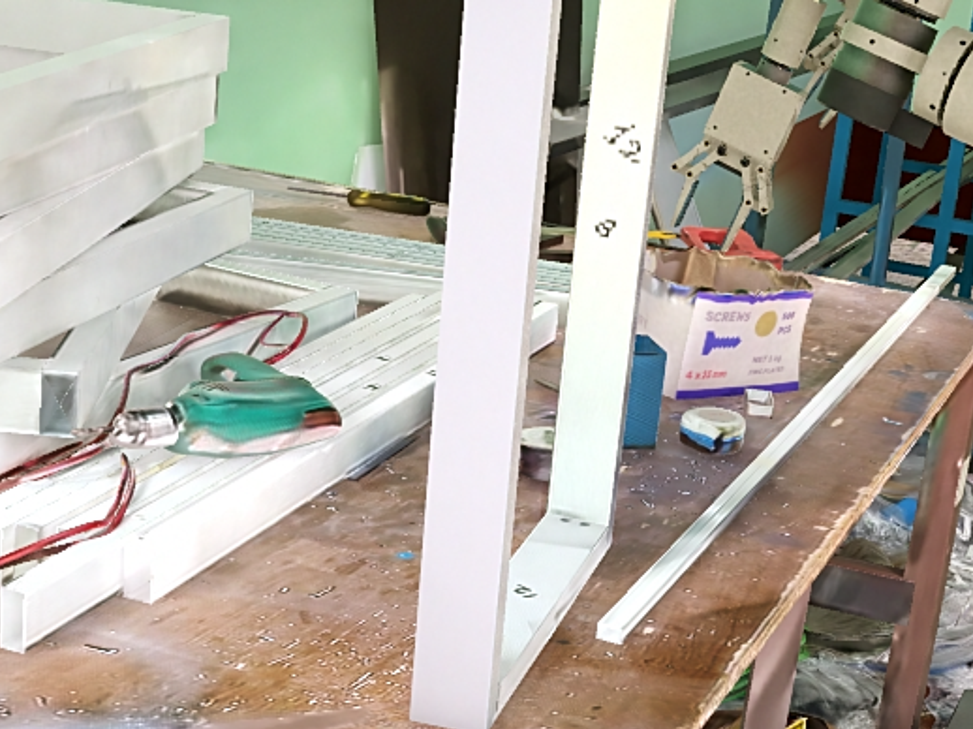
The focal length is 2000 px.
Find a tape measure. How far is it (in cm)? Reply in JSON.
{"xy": [710, 434], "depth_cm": 178.8}
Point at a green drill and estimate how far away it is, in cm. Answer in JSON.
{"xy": [280, 408], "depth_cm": 154.4}
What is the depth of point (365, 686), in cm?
128.1
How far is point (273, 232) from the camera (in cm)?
225.9
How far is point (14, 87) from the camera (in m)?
1.440
